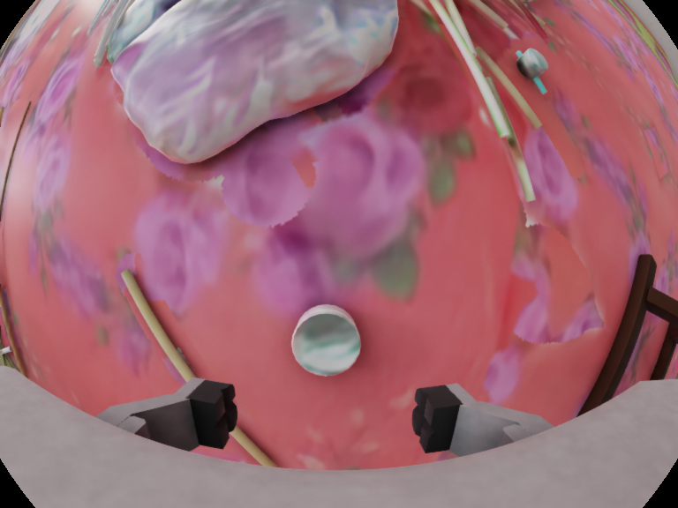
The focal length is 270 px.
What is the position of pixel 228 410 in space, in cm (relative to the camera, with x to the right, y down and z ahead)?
(-3.7, 5.2, 7.5)

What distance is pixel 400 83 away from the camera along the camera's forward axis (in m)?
0.182

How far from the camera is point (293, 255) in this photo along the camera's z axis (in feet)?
0.584

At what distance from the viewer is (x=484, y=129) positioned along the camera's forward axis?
18.5 cm

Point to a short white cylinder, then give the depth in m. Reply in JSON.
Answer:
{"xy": [331, 332], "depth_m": 0.152}

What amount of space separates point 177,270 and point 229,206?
62 millimetres

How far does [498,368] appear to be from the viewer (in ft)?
0.600

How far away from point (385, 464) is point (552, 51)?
47.6 cm

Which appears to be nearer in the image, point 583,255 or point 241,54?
point 241,54

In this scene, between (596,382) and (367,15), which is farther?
(596,382)

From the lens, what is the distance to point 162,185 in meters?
0.175

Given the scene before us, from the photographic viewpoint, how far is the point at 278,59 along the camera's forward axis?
0.460ft

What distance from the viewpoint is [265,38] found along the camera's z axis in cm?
14.0

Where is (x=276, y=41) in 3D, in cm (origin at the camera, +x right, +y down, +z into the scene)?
(-4.1, -14.0, 13.9)

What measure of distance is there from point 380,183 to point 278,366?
146 millimetres

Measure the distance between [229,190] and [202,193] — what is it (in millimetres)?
22

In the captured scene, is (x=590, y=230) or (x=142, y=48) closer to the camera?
(x=142, y=48)

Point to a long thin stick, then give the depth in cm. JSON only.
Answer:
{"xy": [177, 358], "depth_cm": 16.7}

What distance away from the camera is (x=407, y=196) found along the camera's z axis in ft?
0.595
